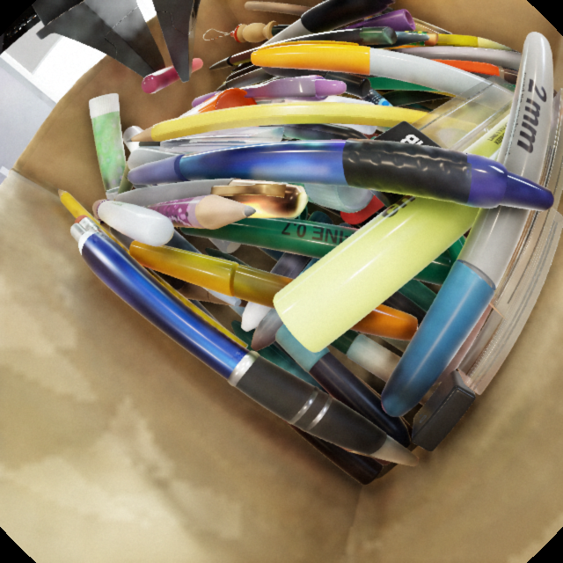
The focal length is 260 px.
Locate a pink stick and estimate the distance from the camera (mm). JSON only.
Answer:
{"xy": [148, 87], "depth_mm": 78}

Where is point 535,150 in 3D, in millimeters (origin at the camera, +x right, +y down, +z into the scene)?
(54, -28, 30)

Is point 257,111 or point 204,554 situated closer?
point 204,554

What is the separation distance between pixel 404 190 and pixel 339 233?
29 millimetres

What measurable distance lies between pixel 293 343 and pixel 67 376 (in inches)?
2.31

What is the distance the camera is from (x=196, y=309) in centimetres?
8.6

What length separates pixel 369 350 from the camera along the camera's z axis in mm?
72

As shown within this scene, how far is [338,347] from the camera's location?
0.077 metres

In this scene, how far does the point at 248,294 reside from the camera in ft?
0.238

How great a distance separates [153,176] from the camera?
0.079 meters

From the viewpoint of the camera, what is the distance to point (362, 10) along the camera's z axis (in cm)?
6.6

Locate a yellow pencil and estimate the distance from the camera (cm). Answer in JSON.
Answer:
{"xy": [355, 111], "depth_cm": 6.7}

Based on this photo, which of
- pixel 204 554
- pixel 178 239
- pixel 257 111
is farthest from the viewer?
pixel 178 239

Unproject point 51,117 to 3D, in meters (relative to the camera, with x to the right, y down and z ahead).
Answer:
(-0.142, -0.101, 0.089)

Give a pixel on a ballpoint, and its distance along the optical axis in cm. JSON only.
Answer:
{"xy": [295, 396], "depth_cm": 5.2}

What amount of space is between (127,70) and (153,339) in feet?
0.579

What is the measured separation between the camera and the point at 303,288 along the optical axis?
0.053 metres

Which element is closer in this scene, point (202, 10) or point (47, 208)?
point (47, 208)

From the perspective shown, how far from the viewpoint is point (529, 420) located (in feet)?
0.085

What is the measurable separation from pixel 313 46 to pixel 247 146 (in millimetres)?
64

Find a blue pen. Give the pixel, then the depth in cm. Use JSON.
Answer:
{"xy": [374, 168], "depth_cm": 4.2}
